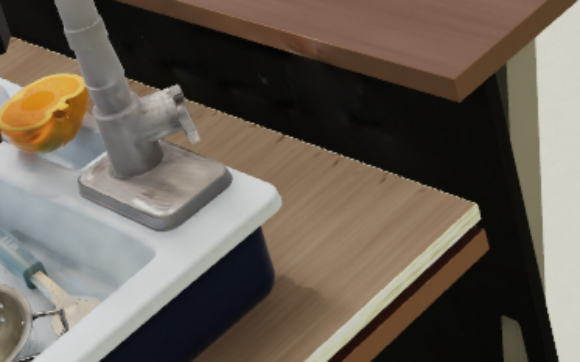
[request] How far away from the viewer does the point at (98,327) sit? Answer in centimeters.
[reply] 81.9 cm.
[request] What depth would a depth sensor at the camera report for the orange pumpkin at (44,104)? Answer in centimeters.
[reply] 96.3 cm.
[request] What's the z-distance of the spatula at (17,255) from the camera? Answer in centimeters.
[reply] 96.2 cm.
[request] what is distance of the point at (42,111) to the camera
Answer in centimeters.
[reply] 95.8 cm.
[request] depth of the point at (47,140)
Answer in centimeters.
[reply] 95.1 cm.
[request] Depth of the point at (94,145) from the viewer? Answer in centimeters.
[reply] 98.6 cm.
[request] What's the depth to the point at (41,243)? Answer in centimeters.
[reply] 98.2 cm.
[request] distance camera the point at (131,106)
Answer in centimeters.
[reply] 89.1 cm.
